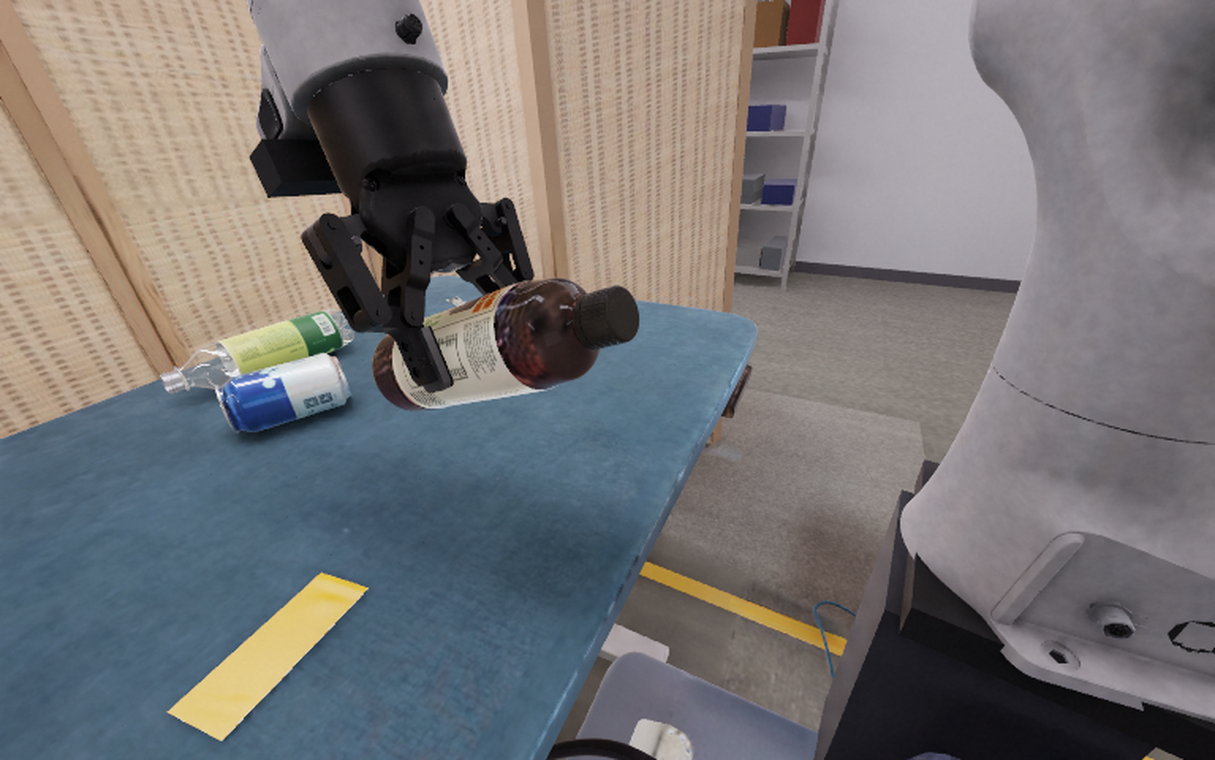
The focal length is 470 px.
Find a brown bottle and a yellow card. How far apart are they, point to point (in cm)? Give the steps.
Brown bottle: at (540, 349), depth ≈ 23.8 cm
Yellow card: at (288, 646), depth ≈ 30.9 cm
Offset in the image plane ≈ 25.7 cm
Depth offset = 30.9 − 23.8 = 7.1 cm
Total distance = √(offset in the image plane² + depth offset²) = √(25.7² + 7.1²) = 26.7 cm
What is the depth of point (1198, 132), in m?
0.204
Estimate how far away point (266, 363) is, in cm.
62.4
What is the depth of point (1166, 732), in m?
0.246
